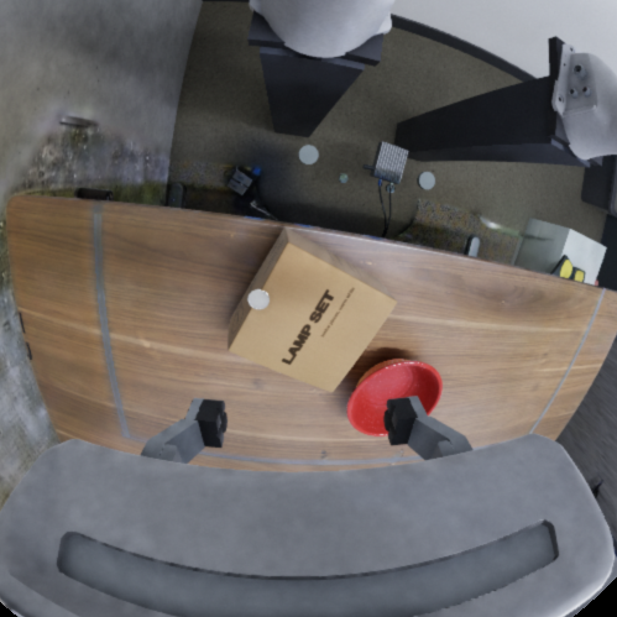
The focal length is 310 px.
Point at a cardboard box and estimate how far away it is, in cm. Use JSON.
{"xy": [341, 319], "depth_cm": 35.1}
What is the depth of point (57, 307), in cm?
42.5
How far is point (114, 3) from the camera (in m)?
0.454
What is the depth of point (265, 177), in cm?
120.8
